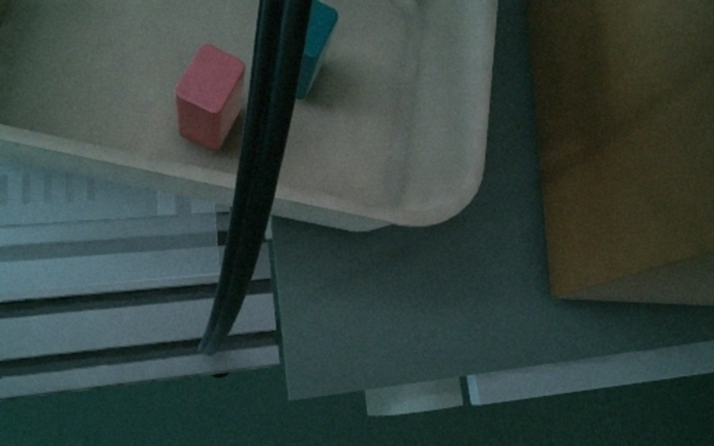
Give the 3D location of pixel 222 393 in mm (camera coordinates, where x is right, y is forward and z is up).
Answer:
(-236, 1066, -299)

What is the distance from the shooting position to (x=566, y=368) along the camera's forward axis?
383mm

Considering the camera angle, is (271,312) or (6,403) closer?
(271,312)

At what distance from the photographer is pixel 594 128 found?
35.1cm

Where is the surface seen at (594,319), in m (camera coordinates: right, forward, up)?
(0.152, 0.390, -0.062)

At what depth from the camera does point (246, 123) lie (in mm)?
126

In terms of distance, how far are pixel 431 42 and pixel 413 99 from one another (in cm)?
3.7

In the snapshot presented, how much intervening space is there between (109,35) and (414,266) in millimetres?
229

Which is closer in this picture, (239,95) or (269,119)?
(269,119)

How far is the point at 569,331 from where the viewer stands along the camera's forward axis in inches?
15.10

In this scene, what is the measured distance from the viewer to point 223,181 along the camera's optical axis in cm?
26.4

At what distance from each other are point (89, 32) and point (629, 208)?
0.32 meters

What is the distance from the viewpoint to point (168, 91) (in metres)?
0.36

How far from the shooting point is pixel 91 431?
1003 millimetres

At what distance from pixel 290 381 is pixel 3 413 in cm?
86.5

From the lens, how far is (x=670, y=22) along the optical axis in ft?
0.97

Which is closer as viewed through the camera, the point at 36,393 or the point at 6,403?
the point at 36,393
